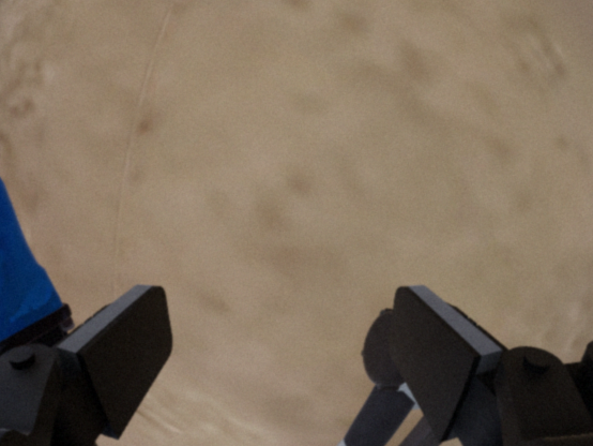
Depth to pixel <3, 329>, please. Report lengths in cm. Round it.
10cm
How far is pixel <377, 376> from me, looking through this camera, in cm? Round it.
15cm
distance from pixel <137, 287> to pixel <4, 362>, in cm? Round it.
4cm
Which is nearest the camera out of pixel <137, 287> and pixel <457, 366>?
pixel <457, 366>
Distance of pixel <398, 291> from the lens, in cm? Round it.
7cm
Say whether pixel <408, 326> is located less than 10cm from the camera that shot this. (yes/no)
yes
Using depth, how far is pixel <377, 376> from pixel <457, 366>, in cm? Round it.
13cm
Compute the norm of the vector from pixel <3, 329> to pixel <408, 326>. Report lengths in cm. Round it.
21cm
